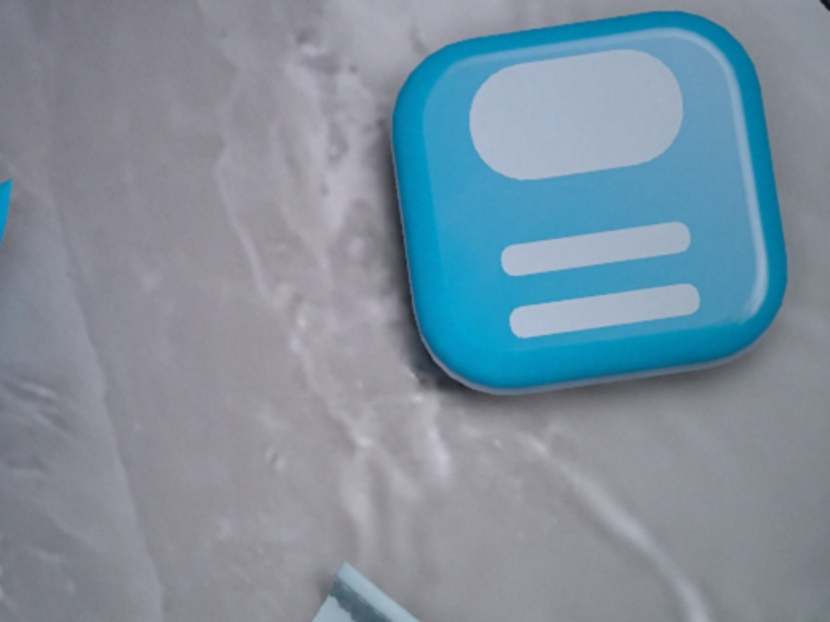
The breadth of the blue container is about 2.4in.
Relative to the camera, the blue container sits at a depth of 18.6in.
